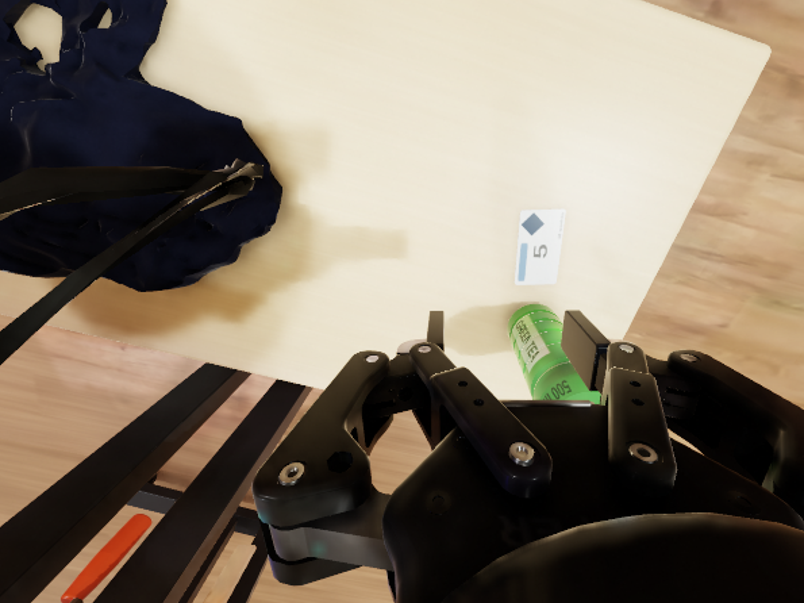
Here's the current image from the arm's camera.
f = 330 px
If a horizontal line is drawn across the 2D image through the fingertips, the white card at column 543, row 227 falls above it.
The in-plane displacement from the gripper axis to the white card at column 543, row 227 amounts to 7.9 cm right and 2.0 cm up.
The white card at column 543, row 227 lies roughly 22.1 cm from the fingertips.
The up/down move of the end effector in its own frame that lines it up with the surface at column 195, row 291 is 5.7 cm down.
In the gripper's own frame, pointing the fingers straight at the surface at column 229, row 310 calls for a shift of 29.4 cm left and 8.2 cm down.
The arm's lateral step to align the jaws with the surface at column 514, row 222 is 4.6 cm right.
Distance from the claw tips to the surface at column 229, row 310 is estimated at 37.0 cm.
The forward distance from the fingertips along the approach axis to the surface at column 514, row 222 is 20.9 cm.
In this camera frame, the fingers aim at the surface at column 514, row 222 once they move up.
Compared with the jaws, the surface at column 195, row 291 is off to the left.
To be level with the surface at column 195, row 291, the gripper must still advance 21.0 cm.
